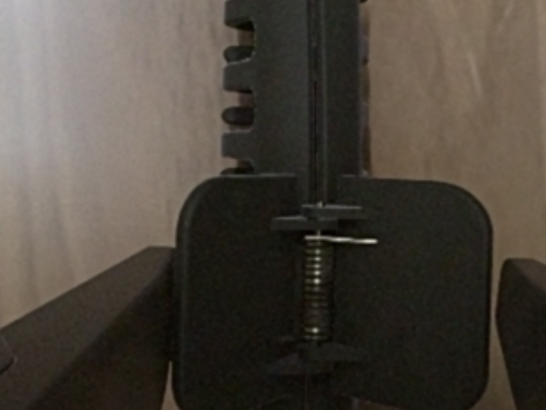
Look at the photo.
Determine whether the black hair clip located at (x=280, y=296) is located at a distance greater than 6.1 centimetres from the camera. yes
Need depth of the spot at (x=227, y=223) from the camera. I'd say 10.7 centimetres.
How far away does the spot at (x=227, y=350) sit from the point where this was shot? It's 10.9 centimetres away.
Depth order question: does the spot at (x=393, y=108) come after the spot at (x=207, y=333) going away from the camera? yes
How far into the scene is the spot at (x=242, y=403), counting from the camera? The depth is 11.3 centimetres.
